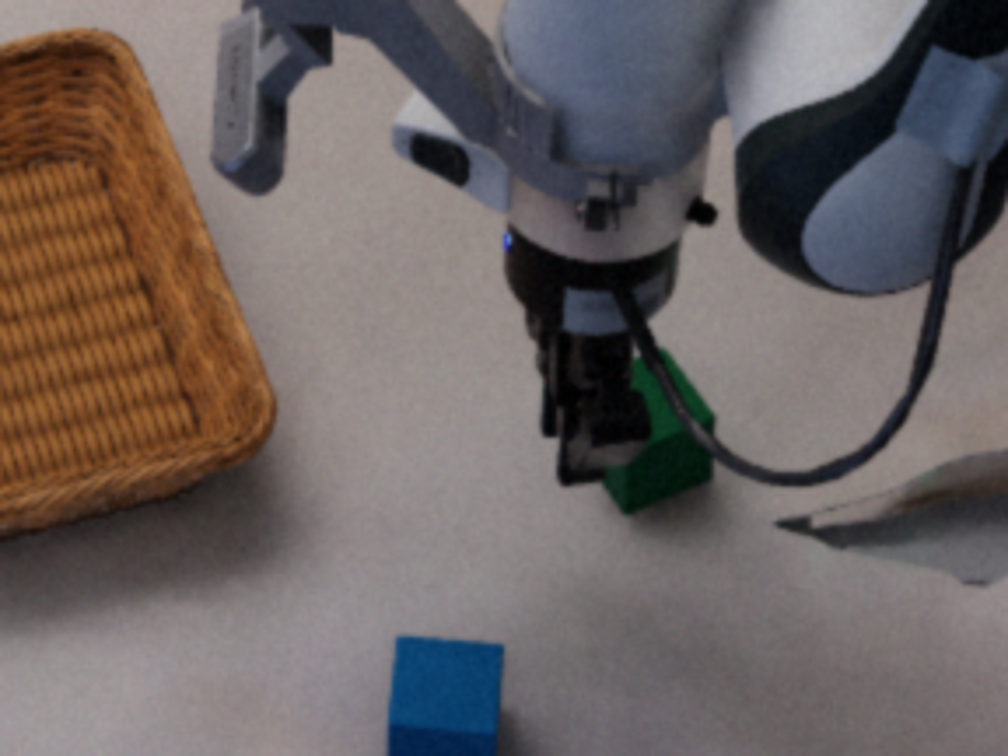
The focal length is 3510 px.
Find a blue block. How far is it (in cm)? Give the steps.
Location: (432, 677)
Edges: (389, 710), (500, 719)
Size in pixels = sqrt((500 - 389)^2 + (719 - 710)^2) = 111 px
Physical size: about 4.9 cm
Depth = focal length * physical size / size in pixels = 3510 * 4.9 / 111 = 154.9 cm
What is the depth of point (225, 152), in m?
1.438
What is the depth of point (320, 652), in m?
1.655
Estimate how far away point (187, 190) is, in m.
1.763
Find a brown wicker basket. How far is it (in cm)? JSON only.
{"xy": [43, 376], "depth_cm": 176.4}
